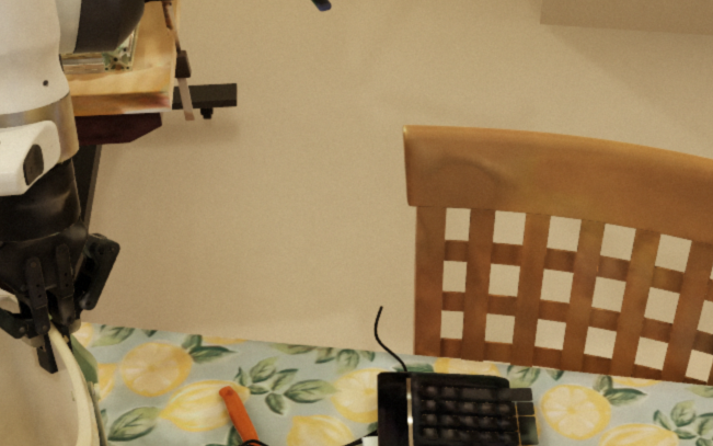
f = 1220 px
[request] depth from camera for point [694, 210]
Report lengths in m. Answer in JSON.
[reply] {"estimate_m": 1.27}
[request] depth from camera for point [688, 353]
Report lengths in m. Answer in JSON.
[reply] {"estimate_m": 1.33}
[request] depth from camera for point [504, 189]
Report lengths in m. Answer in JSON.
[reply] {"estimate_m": 1.31}
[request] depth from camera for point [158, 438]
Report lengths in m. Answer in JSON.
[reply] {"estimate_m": 1.25}
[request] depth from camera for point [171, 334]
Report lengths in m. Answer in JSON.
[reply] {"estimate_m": 1.36}
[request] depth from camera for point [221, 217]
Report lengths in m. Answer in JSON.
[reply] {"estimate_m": 2.68}
